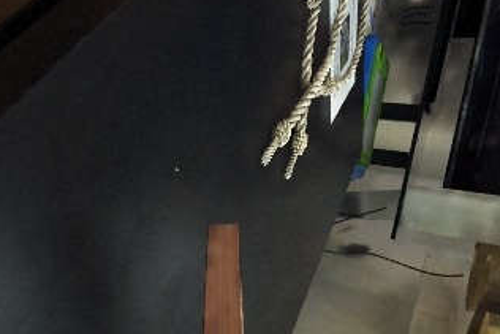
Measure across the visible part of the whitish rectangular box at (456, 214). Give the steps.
Real size ≈ 10.6 cm
Edges: (452, 237), (461, 190)
Size in the image = √((461 - 452)² + (237 - 190)²) = 48 px
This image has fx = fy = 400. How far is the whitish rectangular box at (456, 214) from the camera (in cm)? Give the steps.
Distance = focal length × real size / size in the image = 400 × 10.6 / 48 = 88.3 cm
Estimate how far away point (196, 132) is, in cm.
28.2
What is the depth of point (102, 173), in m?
0.211
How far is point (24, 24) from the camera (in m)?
0.392
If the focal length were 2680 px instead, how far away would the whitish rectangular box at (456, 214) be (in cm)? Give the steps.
Distance = focal length × real size / size in the image = 2680 × 10.6 / 48 = 591.8 cm
